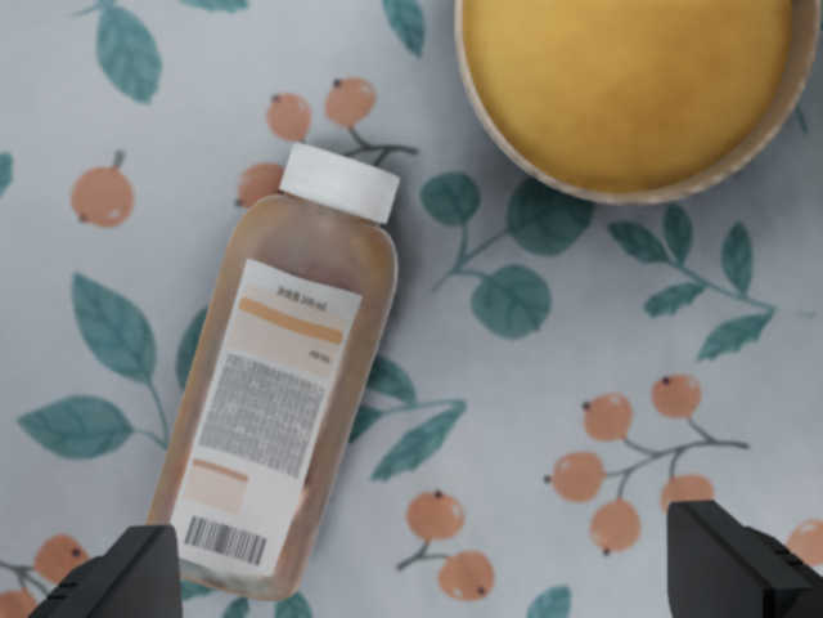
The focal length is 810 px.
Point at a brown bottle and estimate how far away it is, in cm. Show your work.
Position in the image: (286, 326)
Endpoints: (208, 586), (331, 207)
Size in pixels = √((331 - 208)² + (586 - 207)²) = 398 px
Real size ≈ 14.5 cm
Distance = focal length · real size / size in pixels = 810 · 14.5 / 398 = 29.5 cm
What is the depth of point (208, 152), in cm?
31.6
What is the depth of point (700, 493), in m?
0.335
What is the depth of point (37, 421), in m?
0.327
